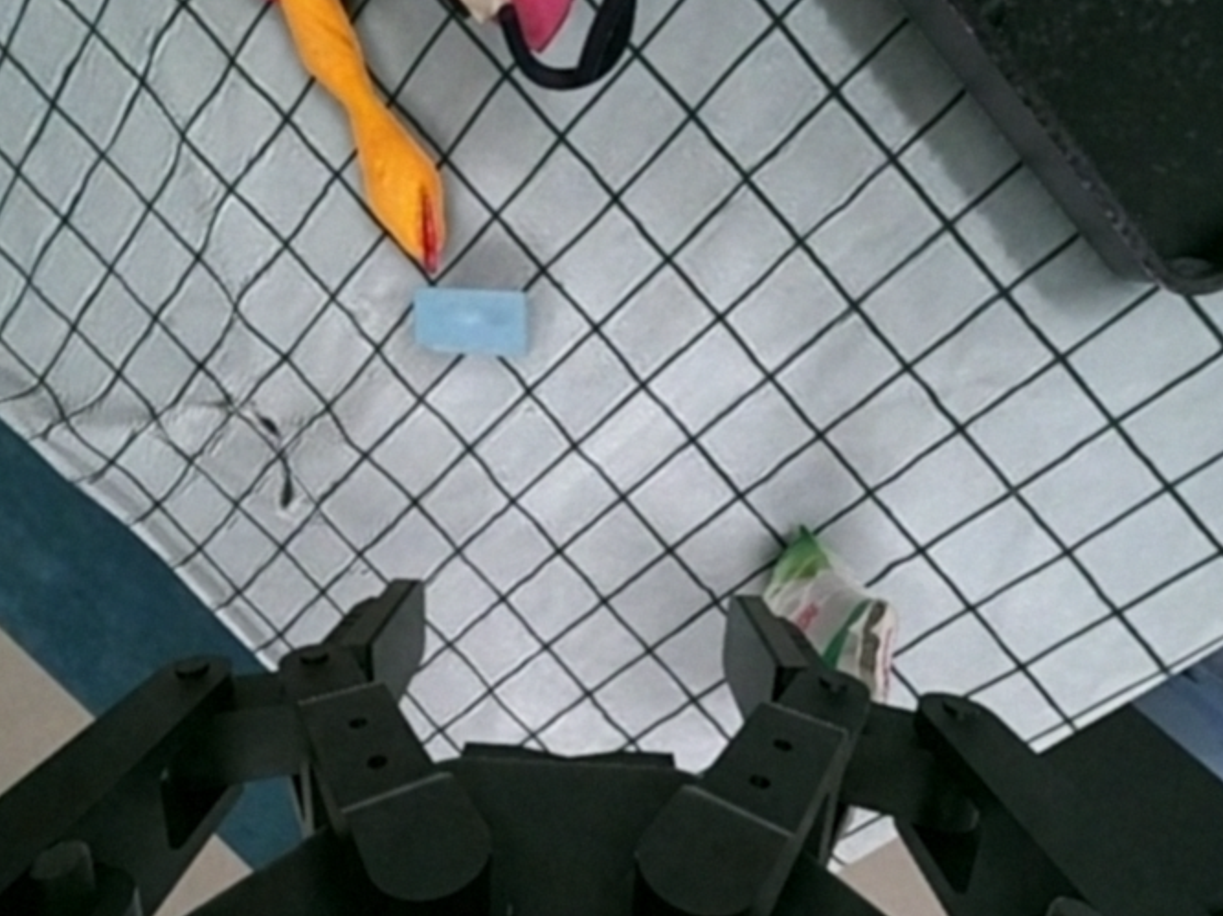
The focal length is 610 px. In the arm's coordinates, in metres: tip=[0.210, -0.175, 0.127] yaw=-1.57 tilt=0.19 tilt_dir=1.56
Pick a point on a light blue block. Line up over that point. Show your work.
Light blue block: pixel (456, 307)
Spot straight below the gripper: (645, 478)
Gap right in the picture ≈ -0.082 m
Gap up in the picture ≈ 0.081 m
Picture right, in the arm's axes = (cos(yaw), sin(yaw)) = (cos(-1.57), sin(-1.57)) = (0.001, -1.000)
Picture up, in the arm's axes = (-sin(yaw), cos(yaw)) = (1.000, 0.001)
Move = gap right · picture right + gap up · picture up = -0.082 · (0.001, -1.000) + 0.081 · (1.000, 0.001) = (0.081, 0.082) m
New position = tip + move = (0.210, -0.175) + (0.081, 0.082) = (0.291, -0.093) m
Length of the move = √(0.081² + 0.082²) = 0.115 m
Lined up already (within 0.02 m)? 0.115 ≥ 0.02, so no
